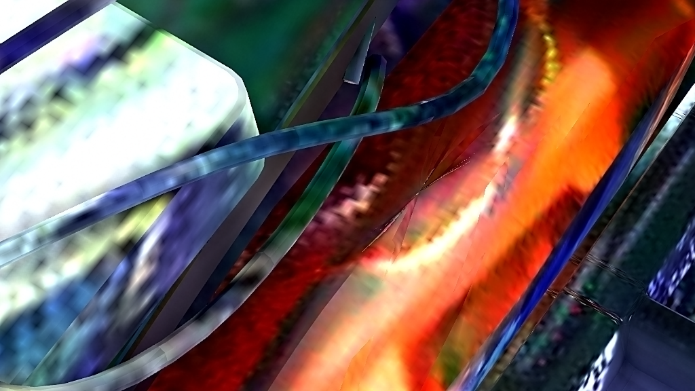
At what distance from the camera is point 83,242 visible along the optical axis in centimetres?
55.6

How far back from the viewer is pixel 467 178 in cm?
71.4

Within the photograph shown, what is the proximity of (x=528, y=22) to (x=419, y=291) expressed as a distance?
9.5cm

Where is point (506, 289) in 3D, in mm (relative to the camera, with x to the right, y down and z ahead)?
(41, 24, 714)

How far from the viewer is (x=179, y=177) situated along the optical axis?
1.821 feet

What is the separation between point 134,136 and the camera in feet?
1.857

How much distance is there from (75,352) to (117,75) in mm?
59

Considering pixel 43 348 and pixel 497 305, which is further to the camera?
pixel 497 305

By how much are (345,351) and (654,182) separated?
105mm

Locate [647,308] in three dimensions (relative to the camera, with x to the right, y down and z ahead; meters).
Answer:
(0.077, 0.029, 0.711)

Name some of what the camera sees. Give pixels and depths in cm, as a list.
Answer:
- dark cable [167, 178]: 55.4 cm

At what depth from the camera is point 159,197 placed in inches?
21.99

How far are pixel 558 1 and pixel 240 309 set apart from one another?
0.137 meters

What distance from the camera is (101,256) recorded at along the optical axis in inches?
21.80

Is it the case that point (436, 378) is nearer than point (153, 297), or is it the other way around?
point (153, 297)

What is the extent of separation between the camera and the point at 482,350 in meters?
0.709

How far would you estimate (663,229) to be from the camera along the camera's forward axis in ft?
2.370
